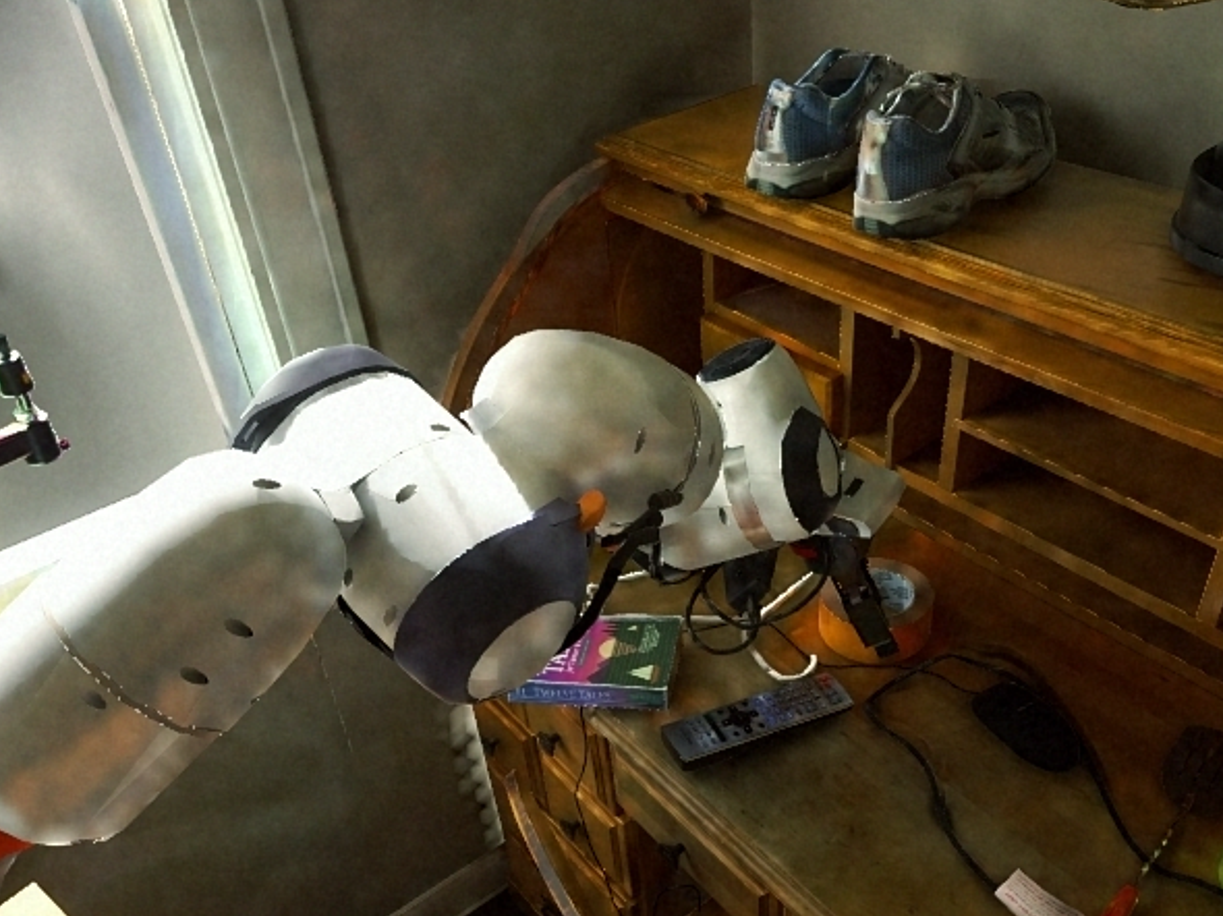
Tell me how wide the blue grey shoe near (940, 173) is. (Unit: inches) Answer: 5.0 inches
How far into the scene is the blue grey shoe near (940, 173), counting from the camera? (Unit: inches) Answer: 36.4 inches
